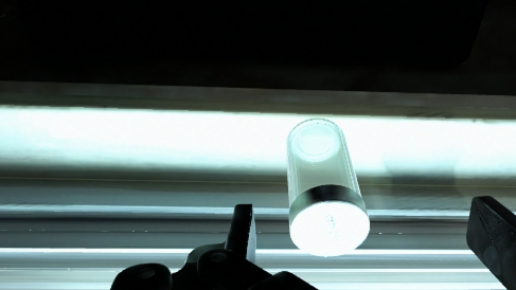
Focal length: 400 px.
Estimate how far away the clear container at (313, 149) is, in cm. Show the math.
Actual span ≈ 4.0 cm
Edge pixels: (287, 166), (350, 154)
Span in pixels = sqrt((350 - 287)^2 + (166 - 154)^2) = 64 px
Distance = focal length * actual span / span in pixels = 400 * 4.0 / 64 = 25.0 cm
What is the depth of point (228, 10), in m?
0.414
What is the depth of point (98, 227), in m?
0.290
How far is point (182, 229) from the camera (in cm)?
29.3
